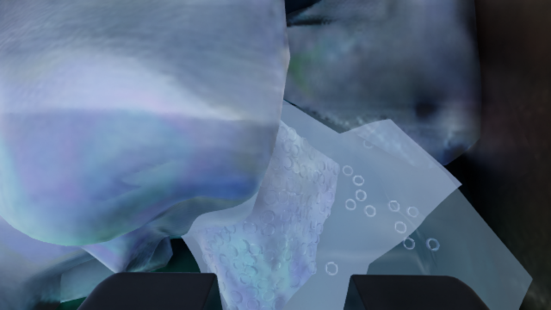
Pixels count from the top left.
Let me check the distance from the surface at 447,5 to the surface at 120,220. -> roughly 22 cm
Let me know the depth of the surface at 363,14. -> roughly 19 cm
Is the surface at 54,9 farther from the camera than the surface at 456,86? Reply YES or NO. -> NO
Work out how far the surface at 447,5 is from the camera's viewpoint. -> roughly 18 cm
